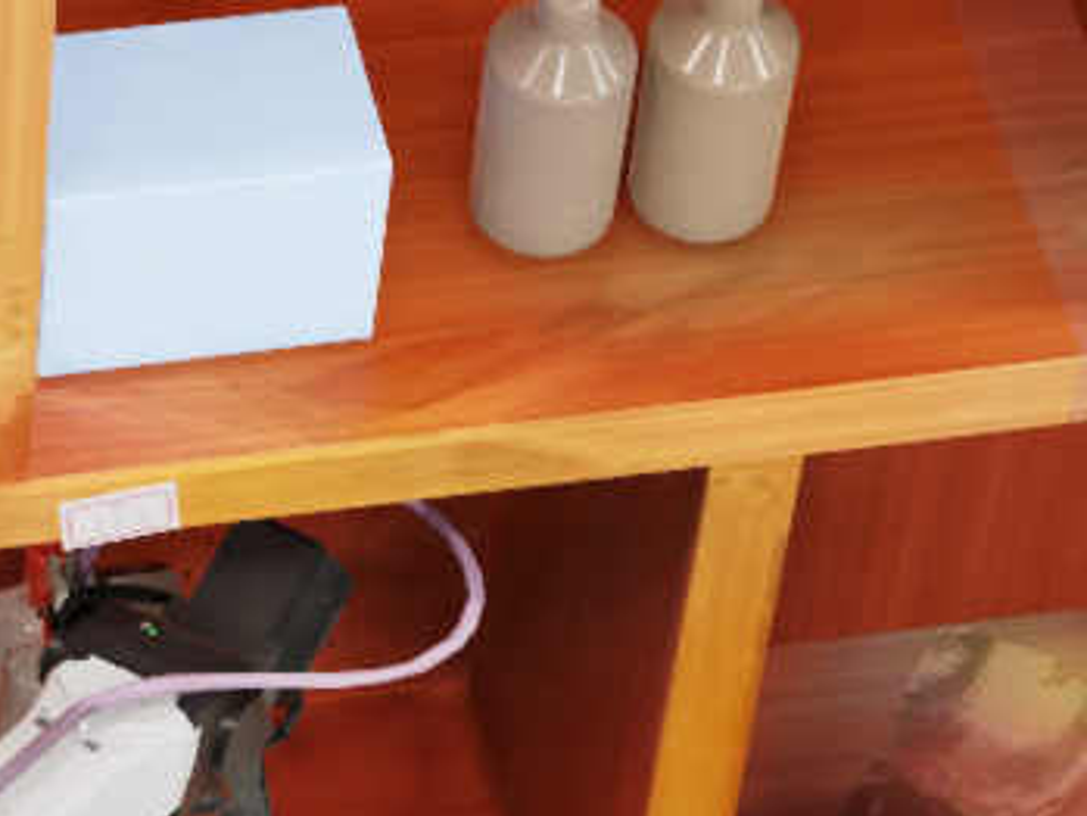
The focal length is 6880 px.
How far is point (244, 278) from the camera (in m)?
2.667
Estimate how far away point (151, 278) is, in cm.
265.6
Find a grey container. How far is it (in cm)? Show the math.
Location: (714, 188)
Edge pixels: (638, 109), (784, 128)
Span in pixels = √((784 − 638)² + (128 − 109)²) = 147 px
Physical span ≈ 5.8 cm
Distance from the camera = focal length × physical span / span in pixels = 6880 × 5.8 / 147 = 271.5 cm
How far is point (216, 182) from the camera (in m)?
2.621
